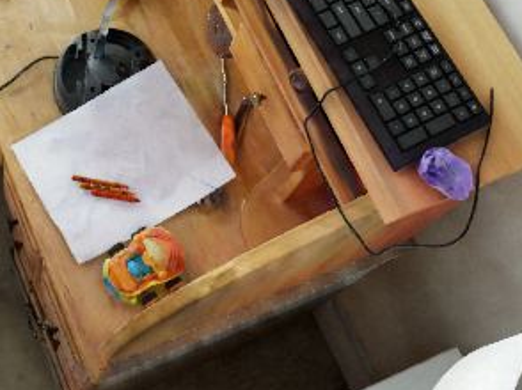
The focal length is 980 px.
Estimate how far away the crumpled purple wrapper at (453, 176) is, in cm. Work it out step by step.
Actual size ≈ 6.1 cm
Endpoints: (424, 156), (470, 189)
Apparent size = sqrt((470 - 424)^2 + (189 - 156)^2) = 57 px
Distance from the camera = focal length * actual size / apparent size = 980 * 6.1 / 57 = 104.9 cm
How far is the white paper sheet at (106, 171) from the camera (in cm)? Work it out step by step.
Actual size ≈ 26.5 cm
Endpoints: (46, 207), (198, 118)
Apparent size = sqrt((198 - 46)^2 + (207 - 118)^2) = 176 px
Distance from the camera = focal length * actual size / apparent size = 980 * 26.5 / 176 = 147.6 cm
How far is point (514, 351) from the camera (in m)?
0.963
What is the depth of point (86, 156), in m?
1.506
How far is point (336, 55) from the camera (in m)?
1.137
